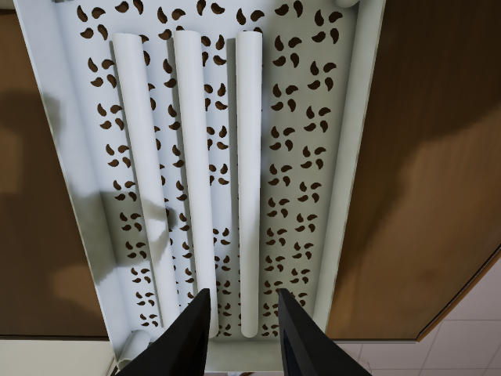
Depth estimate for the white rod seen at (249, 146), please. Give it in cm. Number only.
16.9
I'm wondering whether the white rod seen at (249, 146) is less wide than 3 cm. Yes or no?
Yes
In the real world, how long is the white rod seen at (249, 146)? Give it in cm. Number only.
25.9
